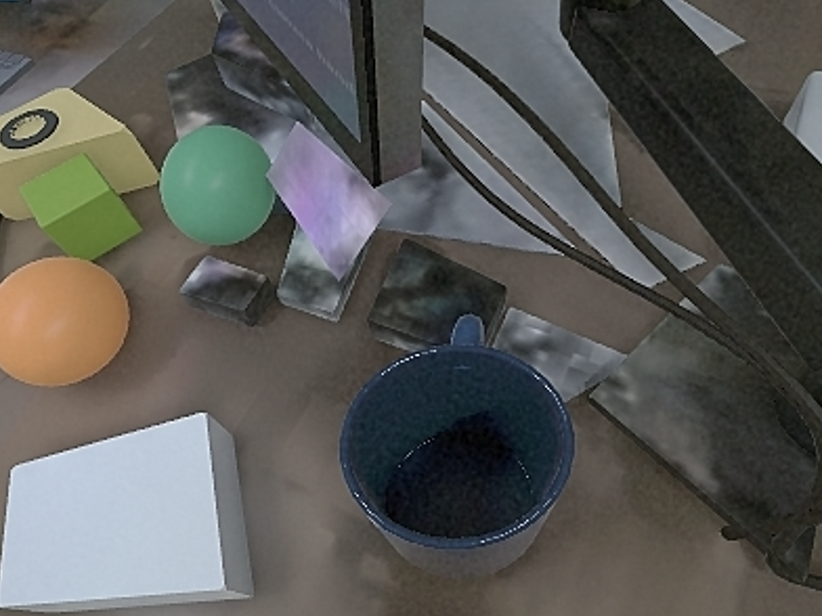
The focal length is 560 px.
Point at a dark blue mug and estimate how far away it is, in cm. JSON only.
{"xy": [439, 466], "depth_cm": 28.6}
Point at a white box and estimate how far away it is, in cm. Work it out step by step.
Pixel: (191, 545)
Opposite edges: (6, 522), (240, 504)
Apparent size = sqrt((240 - 6)^2 + (522 - 504)^2) = 235 px
Real size ≈ 11.3 cm
Distance from the camera = focal length * real size / apparent size = 560 * 11.3 / 235 = 26.9 cm
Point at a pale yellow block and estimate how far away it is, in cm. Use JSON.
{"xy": [32, 139], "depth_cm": 40.7}
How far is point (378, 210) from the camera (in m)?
0.251
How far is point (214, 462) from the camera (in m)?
0.279
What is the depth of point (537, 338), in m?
0.322
